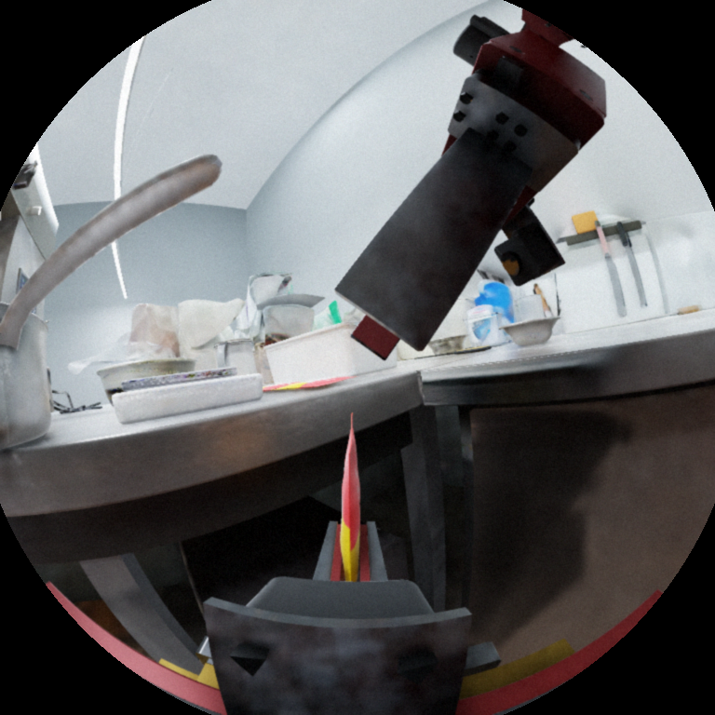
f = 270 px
How far does the white kitchen scale @ (198,390) sit from the gripper fingertips? Reply in plain English.
=> Around 0.15 metres to the white kitchen scale @ (198,390).
